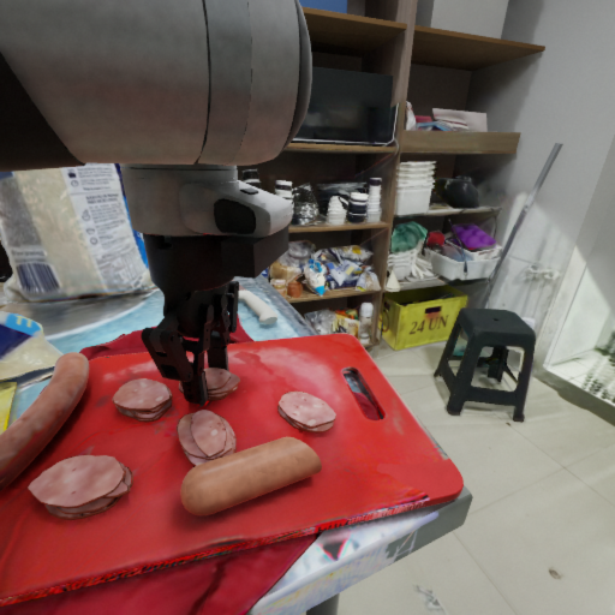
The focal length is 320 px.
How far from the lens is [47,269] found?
0.54 metres

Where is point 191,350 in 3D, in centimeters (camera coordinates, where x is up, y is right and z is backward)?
(-3.9, -10.7, -29.8)

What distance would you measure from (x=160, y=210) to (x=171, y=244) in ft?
0.12

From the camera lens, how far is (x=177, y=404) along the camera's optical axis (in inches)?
12.91

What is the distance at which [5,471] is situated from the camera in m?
0.24

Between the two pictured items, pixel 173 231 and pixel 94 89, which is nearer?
pixel 94 89

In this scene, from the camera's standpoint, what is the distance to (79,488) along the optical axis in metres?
0.23

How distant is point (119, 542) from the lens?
0.21 metres

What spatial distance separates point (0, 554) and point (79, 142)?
0.828 feet

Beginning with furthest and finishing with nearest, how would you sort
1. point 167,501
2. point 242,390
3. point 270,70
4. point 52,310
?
1. point 52,310
2. point 242,390
3. point 167,501
4. point 270,70

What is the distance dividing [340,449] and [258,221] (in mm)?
202

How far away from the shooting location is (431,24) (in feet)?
4.65

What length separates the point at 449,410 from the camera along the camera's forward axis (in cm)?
158.9

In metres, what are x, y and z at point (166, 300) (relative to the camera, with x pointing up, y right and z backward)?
(0.006, -0.119, -0.271)

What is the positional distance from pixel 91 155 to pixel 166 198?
0.275 feet

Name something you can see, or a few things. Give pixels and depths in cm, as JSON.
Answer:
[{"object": "sausage slice", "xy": [303, 412], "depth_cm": 30.7}, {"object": "whole pink sausage", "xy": [55, 395], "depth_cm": 29.1}, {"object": "black plastic stool", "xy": [490, 323], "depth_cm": 149.8}]

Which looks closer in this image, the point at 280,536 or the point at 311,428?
the point at 280,536

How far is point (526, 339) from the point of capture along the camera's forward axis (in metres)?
1.42
